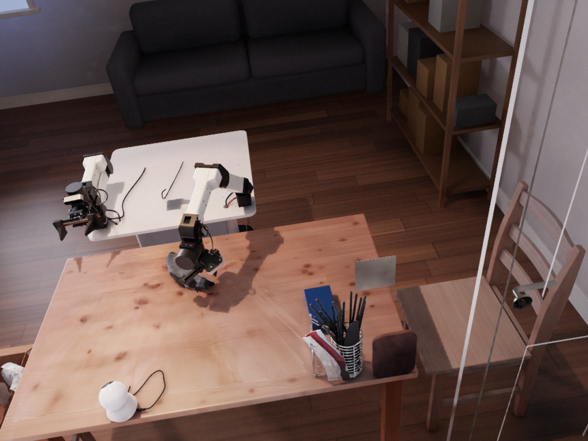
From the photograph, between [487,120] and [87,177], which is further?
[487,120]

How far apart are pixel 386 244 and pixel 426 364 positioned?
121.4cm

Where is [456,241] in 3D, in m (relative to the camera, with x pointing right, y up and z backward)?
(0.936, -0.121, -2.888)

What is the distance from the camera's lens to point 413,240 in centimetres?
292.8

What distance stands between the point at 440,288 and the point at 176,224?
110.2 centimetres

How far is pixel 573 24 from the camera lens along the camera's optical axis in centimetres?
214.8

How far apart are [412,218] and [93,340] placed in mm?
2054

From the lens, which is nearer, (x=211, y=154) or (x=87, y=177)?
(x=87, y=177)

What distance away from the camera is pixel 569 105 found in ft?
7.408

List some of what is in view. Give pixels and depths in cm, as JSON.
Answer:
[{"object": "wooden board", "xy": [386, 354], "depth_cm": 133.4}, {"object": "spatula", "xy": [350, 338], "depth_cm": 131.6}]

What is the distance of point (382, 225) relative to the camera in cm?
306.3

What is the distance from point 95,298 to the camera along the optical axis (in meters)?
1.758

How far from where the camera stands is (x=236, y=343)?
1546 millimetres

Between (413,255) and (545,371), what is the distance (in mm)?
895

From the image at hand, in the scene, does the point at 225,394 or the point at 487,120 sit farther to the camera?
the point at 487,120

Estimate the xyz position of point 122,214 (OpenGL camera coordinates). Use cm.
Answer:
(-72.3, 2.5, -210.6)

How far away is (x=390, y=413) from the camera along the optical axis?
1.585 m

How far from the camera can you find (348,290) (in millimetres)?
1674
